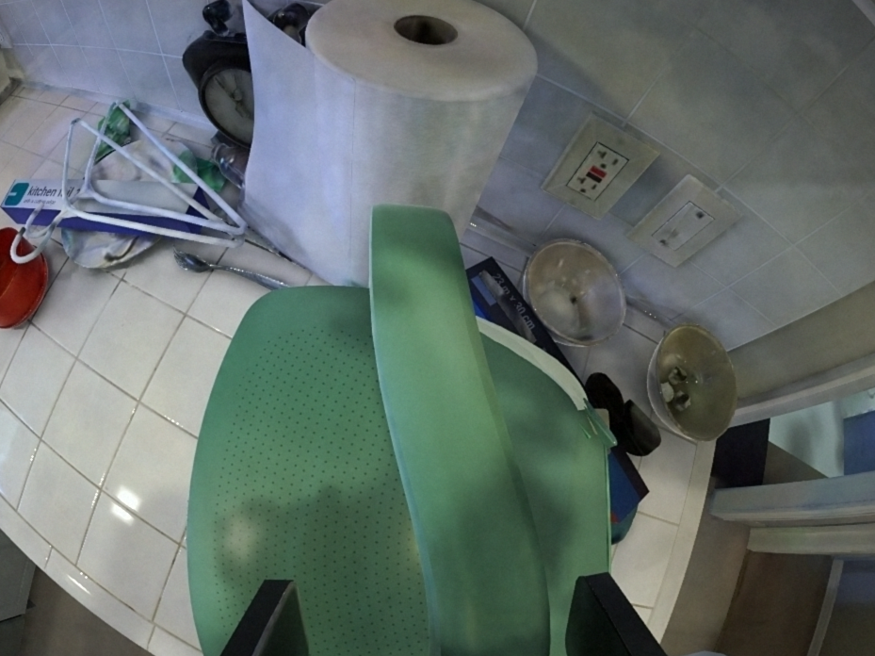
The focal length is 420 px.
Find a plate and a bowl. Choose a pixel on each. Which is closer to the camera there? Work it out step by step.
Plate: at (92, 242), depth ≈ 40.5 cm
Bowl: at (579, 318), depth ≈ 48.2 cm
Comparison: 40.5 < 48.2
Answer: plate
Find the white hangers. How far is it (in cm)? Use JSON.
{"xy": [66, 211], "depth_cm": 33.4}
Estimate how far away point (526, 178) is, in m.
0.408
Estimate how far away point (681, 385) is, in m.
0.485
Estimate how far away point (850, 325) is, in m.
0.326
